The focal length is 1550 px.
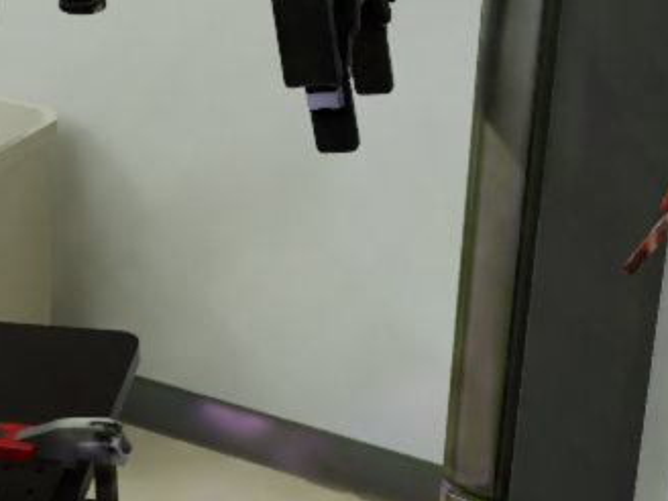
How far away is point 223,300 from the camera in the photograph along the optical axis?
2561 mm

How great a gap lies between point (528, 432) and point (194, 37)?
4.024ft

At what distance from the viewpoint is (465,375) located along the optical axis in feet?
4.305

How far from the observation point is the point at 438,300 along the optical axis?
2.369 m

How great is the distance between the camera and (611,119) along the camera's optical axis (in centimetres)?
115.6

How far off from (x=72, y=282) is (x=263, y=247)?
0.411 metres

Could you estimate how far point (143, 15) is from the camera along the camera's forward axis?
2.397 m

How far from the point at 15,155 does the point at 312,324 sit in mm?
540

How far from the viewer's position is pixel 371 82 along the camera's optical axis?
867 millimetres

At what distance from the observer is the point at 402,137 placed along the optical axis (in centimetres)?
228.0

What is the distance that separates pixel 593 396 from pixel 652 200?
0.184 m

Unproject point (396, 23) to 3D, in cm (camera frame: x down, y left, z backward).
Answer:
(-32.3, -8.8, -220.7)

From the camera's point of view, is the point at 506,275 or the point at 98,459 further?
the point at 506,275

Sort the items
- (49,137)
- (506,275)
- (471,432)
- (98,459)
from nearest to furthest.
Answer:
1. (98,459)
2. (506,275)
3. (471,432)
4. (49,137)

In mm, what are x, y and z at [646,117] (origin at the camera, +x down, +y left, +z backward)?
(-98, -229, -1142)

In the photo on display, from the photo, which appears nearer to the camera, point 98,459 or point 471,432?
point 98,459

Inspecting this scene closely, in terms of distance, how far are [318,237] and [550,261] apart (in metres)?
1.208

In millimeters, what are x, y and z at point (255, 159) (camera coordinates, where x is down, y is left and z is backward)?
(-141, 122, -2415)

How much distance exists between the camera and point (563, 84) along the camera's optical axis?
3.815ft

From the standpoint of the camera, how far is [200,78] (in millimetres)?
2398

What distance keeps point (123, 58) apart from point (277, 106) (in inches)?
10.96

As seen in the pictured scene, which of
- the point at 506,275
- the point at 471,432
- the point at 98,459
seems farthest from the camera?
the point at 471,432
